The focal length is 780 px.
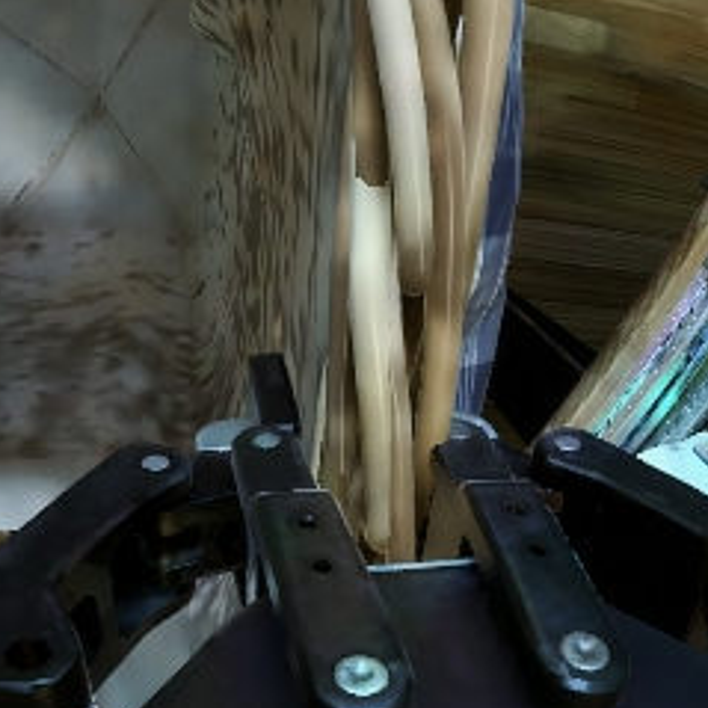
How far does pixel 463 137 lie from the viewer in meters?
0.110

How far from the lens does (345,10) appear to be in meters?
0.131

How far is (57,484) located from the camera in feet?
1.022

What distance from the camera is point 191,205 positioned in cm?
58.3

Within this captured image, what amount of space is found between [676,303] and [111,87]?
1.773 ft

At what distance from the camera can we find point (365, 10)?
105mm

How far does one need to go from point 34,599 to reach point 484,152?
3.42 inches

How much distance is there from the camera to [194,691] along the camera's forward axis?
0.255 feet

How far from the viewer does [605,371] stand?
726mm

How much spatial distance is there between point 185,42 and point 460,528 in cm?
51.7

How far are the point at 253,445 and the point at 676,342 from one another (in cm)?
65.2

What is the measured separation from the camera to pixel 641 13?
134.9 centimetres

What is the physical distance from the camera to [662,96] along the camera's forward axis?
56.31 inches

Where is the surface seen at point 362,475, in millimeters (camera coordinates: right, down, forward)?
(2, 21, 135)

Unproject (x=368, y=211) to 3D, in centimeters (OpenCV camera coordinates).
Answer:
(0.2, -2.1, 11.4)

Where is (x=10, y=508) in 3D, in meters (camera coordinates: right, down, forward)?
(-0.143, 0.065, 0.298)
